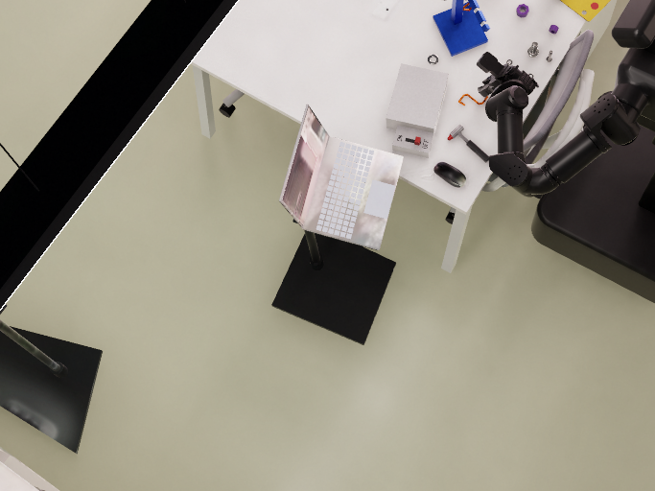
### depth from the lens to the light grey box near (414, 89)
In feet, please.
12.9 ft

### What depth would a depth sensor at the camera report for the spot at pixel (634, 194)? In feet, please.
14.1 ft

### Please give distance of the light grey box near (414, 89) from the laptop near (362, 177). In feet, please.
1.2 ft

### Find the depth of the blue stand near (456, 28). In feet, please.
13.3 ft

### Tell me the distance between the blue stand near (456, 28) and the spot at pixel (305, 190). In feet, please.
2.7 ft

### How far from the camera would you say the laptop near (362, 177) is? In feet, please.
12.3 ft

